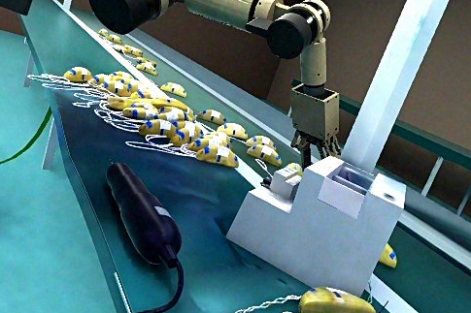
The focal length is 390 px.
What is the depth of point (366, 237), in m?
0.455
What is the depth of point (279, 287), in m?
0.456
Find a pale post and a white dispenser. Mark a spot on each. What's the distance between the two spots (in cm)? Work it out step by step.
Pale post: pixel (410, 44), depth ≈ 56.1 cm
White dispenser: pixel (315, 210), depth ≈ 47.8 cm
Difference across the image ≈ 27.1 cm
Depth difference = 56.1 − 47.8 = 8.3 cm
Straight-line distance = √(difference across the image² + depth difference²) = √(27.1² + 8.3²) = 28.3 cm
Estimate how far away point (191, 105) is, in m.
1.295
